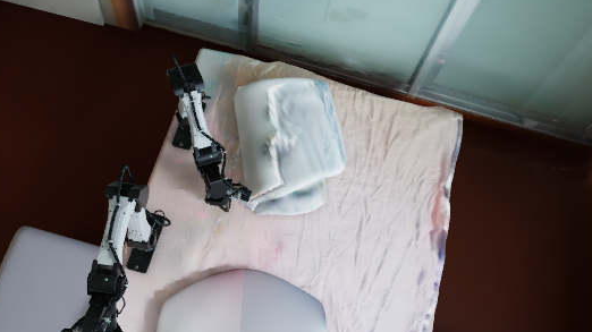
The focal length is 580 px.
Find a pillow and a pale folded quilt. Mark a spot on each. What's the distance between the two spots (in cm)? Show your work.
Pillow: at (287, 329), depth: about 176.4 cm
Pale folded quilt: at (293, 124), depth: about 198.9 cm
Difference in the image plane: about 63.2 cm
Depth difference = 198.9 - 176.4 = 22.5 cm
Straight-line distance = sqrt(difference in the image plane^2 + depth difference^2) = sqrt(63.2^2 + 22.5^2) = 67.1 cm
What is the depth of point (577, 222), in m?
2.45
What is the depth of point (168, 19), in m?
2.82
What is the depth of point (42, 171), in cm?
246.6
